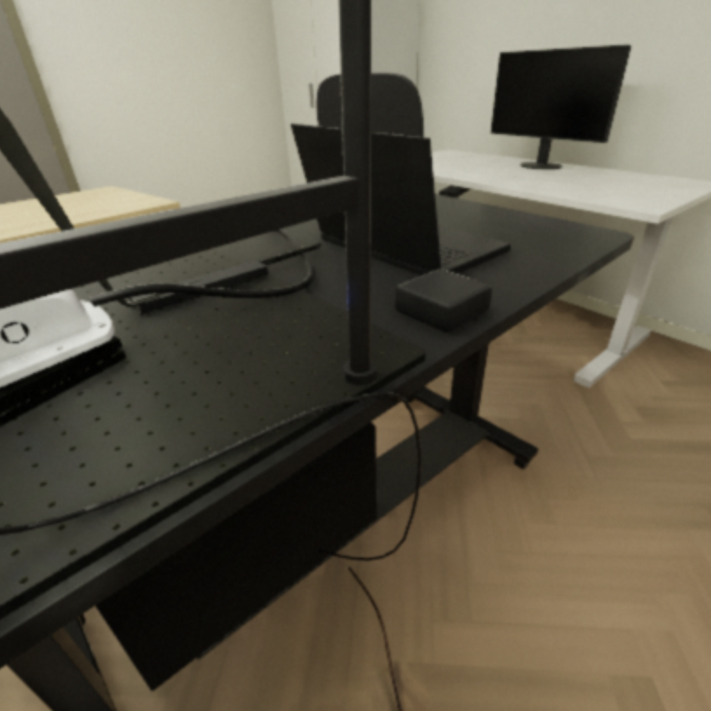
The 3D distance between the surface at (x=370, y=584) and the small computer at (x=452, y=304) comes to eighty-two centimetres.
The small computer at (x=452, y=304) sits sixty centimetres from the camera.
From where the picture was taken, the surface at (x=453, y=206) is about one hundred twenty-five centimetres away.
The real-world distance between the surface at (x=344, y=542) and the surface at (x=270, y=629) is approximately twenty-five centimetres.
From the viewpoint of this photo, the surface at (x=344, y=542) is one hundred eight centimetres away.
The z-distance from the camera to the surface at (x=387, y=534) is one hundred twenty-one centimetres.
